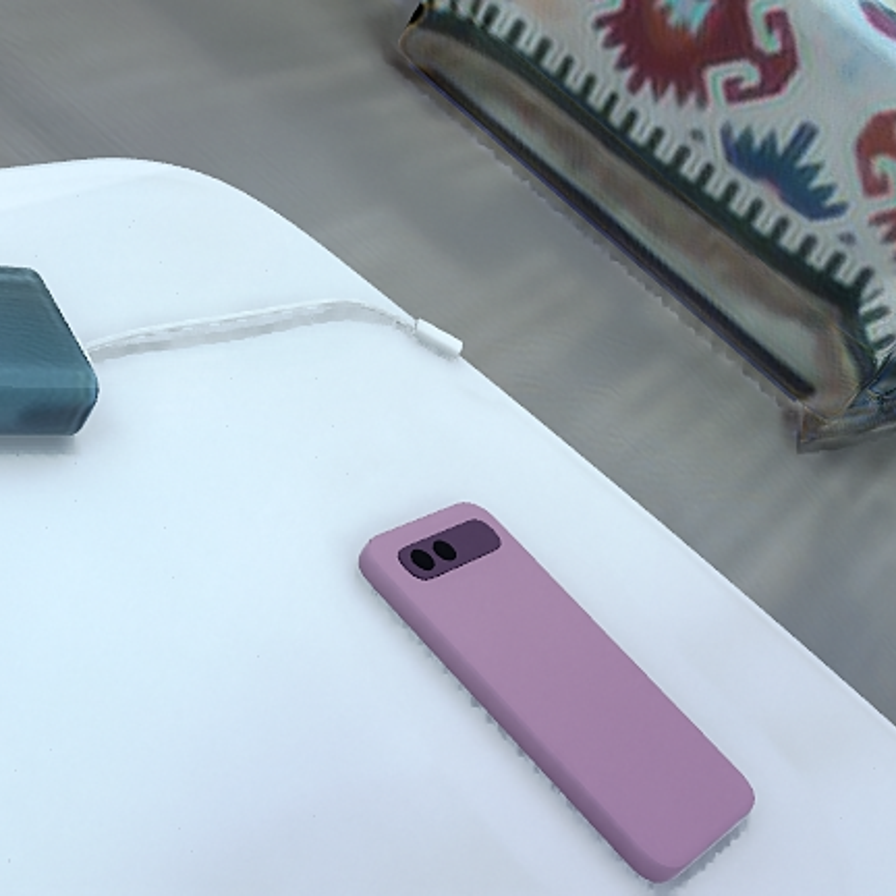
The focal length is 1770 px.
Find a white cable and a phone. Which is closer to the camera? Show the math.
White cable: at (430, 334), depth ~ 77.5 cm
Phone: at (536, 662), depth ~ 63.2 cm
Comparison: 63.2 < 77.5
Closer to the camera: phone
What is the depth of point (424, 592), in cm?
62.8
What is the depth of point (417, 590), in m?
0.627
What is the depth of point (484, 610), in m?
0.638
